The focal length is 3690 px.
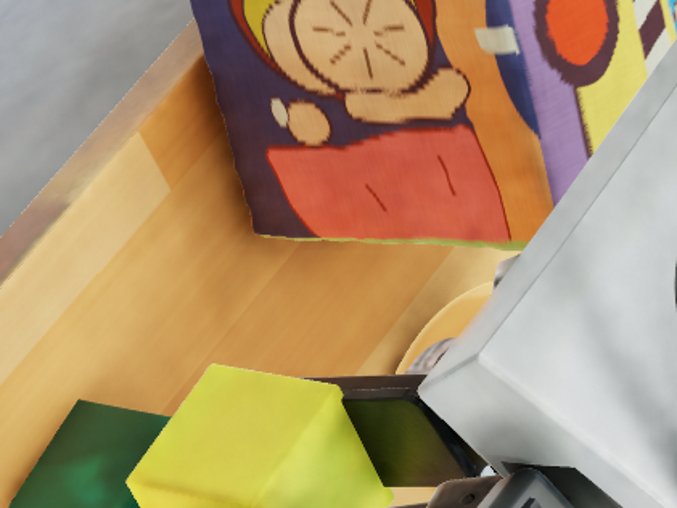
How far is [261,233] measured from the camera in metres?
0.719

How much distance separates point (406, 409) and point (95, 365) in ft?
0.260

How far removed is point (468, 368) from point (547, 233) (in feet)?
0.093

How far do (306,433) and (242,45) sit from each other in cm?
9.6

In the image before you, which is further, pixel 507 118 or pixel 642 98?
pixel 507 118

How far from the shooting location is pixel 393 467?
64.9 cm

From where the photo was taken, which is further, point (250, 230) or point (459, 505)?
point (250, 230)

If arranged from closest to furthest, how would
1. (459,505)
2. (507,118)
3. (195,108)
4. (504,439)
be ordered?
1. (504,439)
2. (459,505)
3. (507,118)
4. (195,108)

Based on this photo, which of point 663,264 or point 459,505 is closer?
point 663,264

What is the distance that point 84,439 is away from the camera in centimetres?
67.4

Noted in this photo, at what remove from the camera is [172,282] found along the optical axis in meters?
0.705

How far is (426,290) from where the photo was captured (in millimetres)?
763

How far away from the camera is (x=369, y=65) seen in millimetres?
683

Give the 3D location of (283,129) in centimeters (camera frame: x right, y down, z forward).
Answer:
(-1.0, -2.4, 70.2)

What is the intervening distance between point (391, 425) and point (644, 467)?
0.631 ft

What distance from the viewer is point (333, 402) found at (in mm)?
641

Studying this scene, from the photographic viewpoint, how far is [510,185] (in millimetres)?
674

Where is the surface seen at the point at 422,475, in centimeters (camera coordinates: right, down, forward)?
(1.5, 3.9, 64.6)

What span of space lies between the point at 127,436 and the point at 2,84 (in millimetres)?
127

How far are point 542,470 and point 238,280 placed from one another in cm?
26.7

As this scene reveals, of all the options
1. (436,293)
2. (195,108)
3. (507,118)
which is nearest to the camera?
(507,118)

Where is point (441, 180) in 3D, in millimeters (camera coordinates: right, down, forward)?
(19, -14, 684)

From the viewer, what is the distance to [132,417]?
26.55 inches
